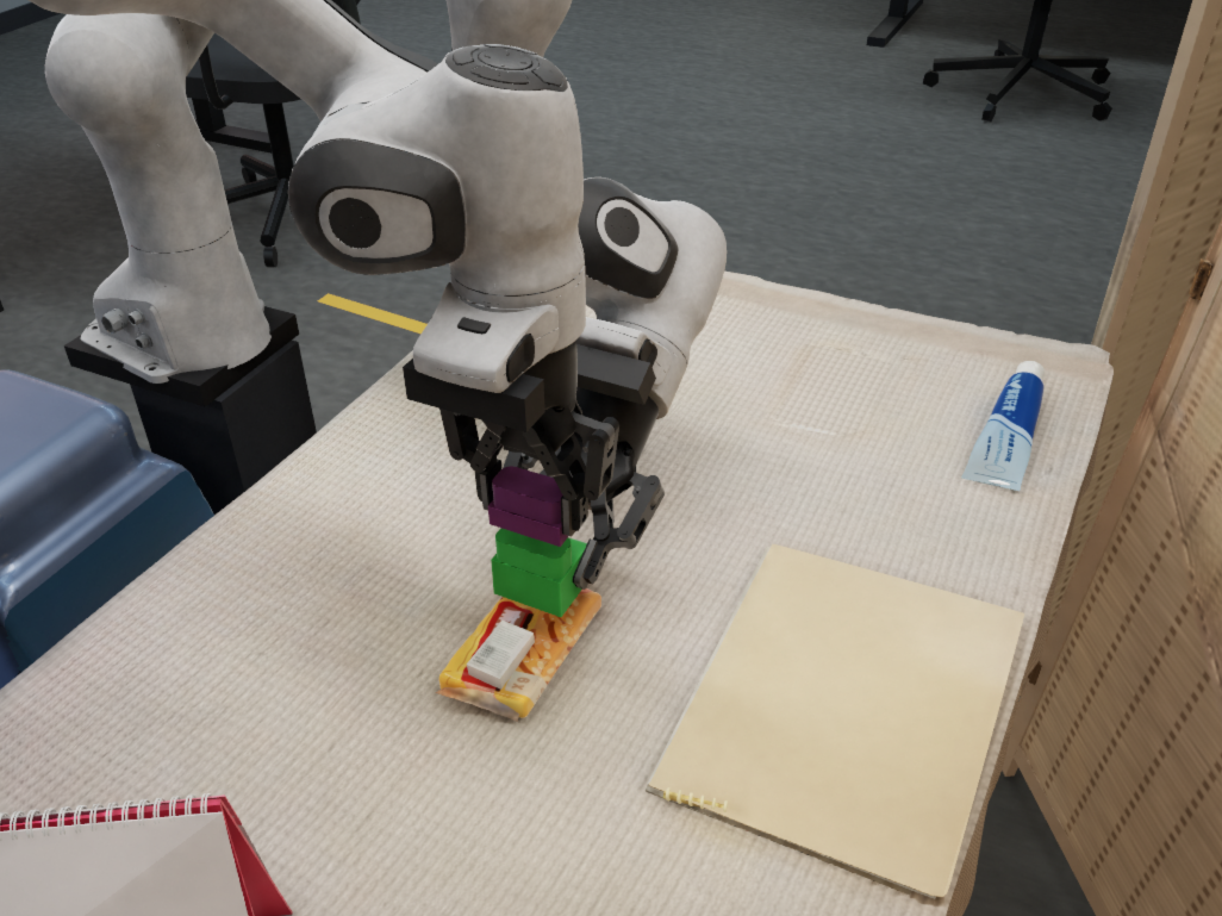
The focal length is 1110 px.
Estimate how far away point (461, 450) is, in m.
0.833
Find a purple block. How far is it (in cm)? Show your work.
Location: (531, 508)
Edges: (521, 534), (541, 474)
Size in the image = √((541 − 521)² + (534 − 474)²) = 63 px
True size ≈ 4.9 cm
Depth = focal length × true size / size in the image = 1110 × 4.9 / 63 = 86.3 cm
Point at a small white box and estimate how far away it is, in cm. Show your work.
Location: (509, 636)
Edges: (481, 681), (519, 627)
Size in the image = √((519 − 481)² + (681 − 627)²) = 66 px
True size ≈ 5.5 cm
Depth = focal length × true size / size in the image = 1110 × 5.5 / 66 = 92.5 cm
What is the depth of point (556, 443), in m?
0.784
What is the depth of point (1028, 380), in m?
1.145
